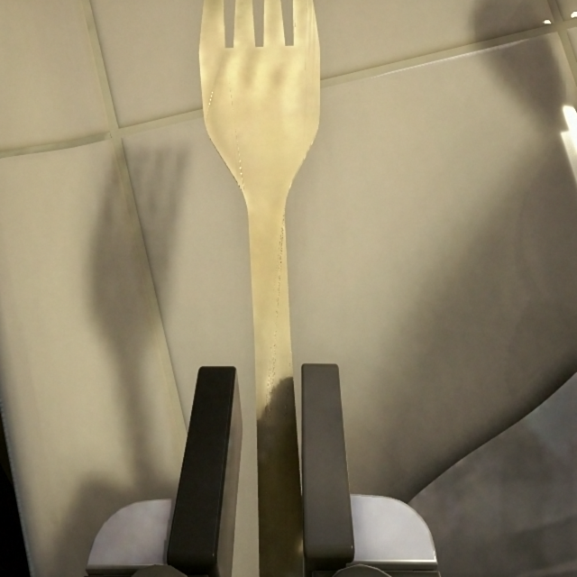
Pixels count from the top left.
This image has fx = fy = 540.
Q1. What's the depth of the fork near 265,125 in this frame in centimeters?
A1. 10.8

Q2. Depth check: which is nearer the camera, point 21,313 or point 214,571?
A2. point 214,571

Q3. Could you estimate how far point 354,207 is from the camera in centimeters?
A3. 17.5

